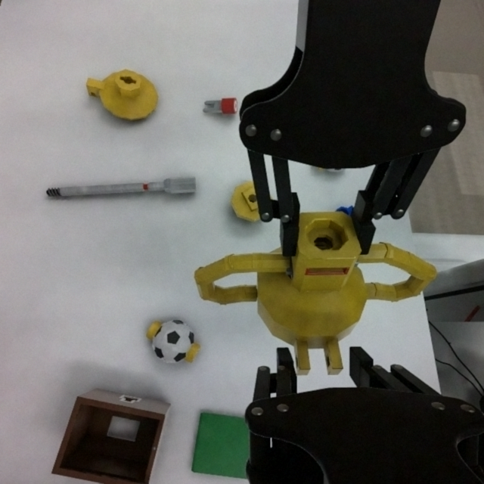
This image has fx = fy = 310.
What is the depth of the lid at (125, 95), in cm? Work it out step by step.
Real size ~ 7.1 cm
Endpoints: (102, 101), (154, 88)
Size in the image = sqrt((154 - 102)**2 + (101 - 88)**2) = 54 px
Distance = focal length * real size / size in the image = 310 * 7.1 / 54 = 40.8 cm
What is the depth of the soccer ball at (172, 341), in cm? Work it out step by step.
Real size ~ 4.2 cm
Endpoints: (155, 351), (192, 331)
Size in the image = sqrt((192 - 155)**2 + (351 - 331)**2) = 42 px
Distance = focal length * real size / size in the image = 310 * 4.2 / 42 = 31.0 cm
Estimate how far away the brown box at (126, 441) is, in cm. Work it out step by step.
Real size ~ 8.1 cm
Endpoints: (65, 429), (160, 448)
Size in the image = sqrt((160 - 65)**2 + (448 - 429)**2) = 97 px
Distance = focal length * real size / size in the image = 310 * 8.1 / 97 = 25.9 cm
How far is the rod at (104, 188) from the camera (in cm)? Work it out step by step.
Real size ~ 17.5 cm
Endpoints: (46, 191), (195, 184)
Size in the image = sqrt((195 - 46)**2 + (191 - 184)**2) = 149 px
Distance = focal length * real size / size in the image = 310 * 17.5 / 149 = 36.4 cm
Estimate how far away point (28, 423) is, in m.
0.304
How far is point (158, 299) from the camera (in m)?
0.352
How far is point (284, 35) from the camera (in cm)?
49.3
